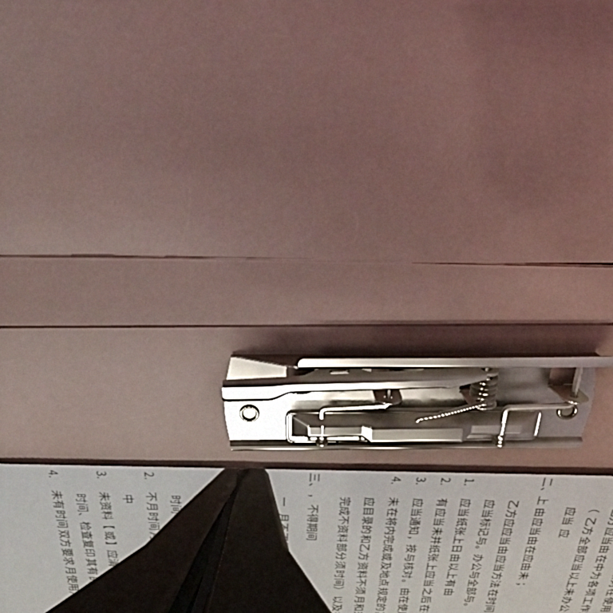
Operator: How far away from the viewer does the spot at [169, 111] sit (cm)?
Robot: 11.3
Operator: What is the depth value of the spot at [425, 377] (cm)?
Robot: 12.7
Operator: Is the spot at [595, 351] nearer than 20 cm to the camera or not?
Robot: Yes
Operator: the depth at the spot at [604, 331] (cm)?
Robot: 13.6
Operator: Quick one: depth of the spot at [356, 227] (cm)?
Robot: 12.4
